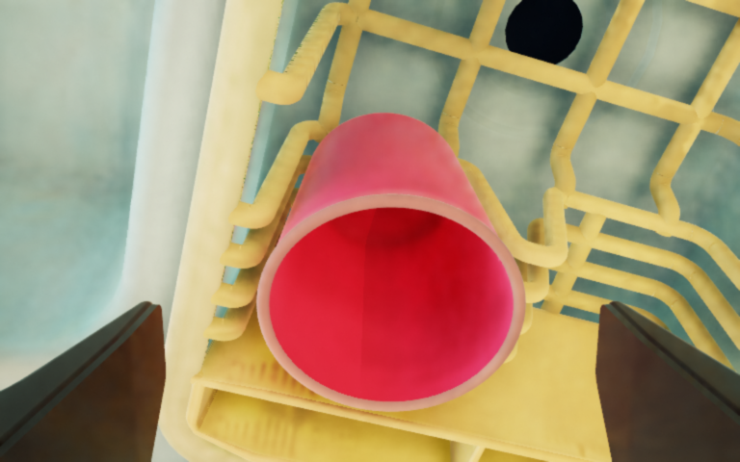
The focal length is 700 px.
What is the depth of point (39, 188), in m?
0.176
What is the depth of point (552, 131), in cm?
16.9
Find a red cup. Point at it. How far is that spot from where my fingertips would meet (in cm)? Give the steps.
Where the fingertips would meet: pixel (381, 342), depth ≈ 10.0 cm
Red cup: pixel (399, 325), depth ≈ 13.7 cm
Forward = object depth − fingertip depth = 13.7 − 10.0 = 3.7 cm
Right of the fingertips ≈ 0.4 cm
Down from the fingertips ≈ 0.3 cm
Straight-line distance = √(forward² + right² + down²) = √(3.7² + 0.4² + 0.3²) = 3.7 cm
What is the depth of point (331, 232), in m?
0.153
